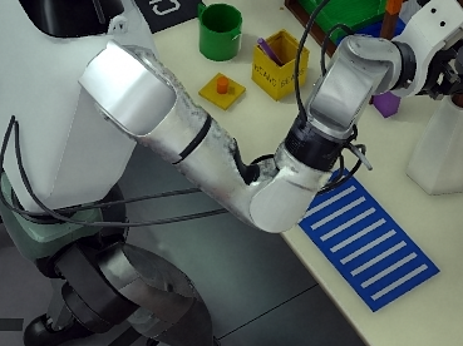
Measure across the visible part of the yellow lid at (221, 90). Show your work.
Actual size ~ 4.7 cm
Edges: (207, 82), (236, 100)
Apparent size = sqrt((236 - 207)**2 + (100 - 82)**2) = 34 px
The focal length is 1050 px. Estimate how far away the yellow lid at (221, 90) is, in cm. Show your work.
Distance from the camera = focal length * actual size / apparent size = 1050 * 4.7 / 34 = 145.1 cm
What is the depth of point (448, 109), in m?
1.25
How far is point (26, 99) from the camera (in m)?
1.14
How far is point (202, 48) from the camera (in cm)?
145.7
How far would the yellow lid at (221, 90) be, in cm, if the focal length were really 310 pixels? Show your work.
Distance from the camera = focal length * actual size / apparent size = 310 * 4.7 / 34 = 42.9 cm
